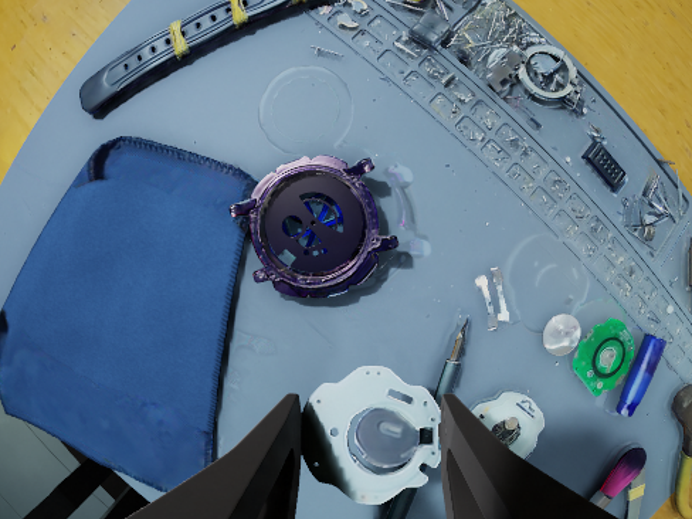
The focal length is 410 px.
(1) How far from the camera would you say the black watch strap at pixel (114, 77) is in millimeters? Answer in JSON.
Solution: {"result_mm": 159}
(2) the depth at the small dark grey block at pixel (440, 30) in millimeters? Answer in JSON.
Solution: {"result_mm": 152}
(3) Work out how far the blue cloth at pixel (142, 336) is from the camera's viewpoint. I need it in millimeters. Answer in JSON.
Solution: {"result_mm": 171}
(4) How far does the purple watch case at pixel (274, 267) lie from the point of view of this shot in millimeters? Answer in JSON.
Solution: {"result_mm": 155}
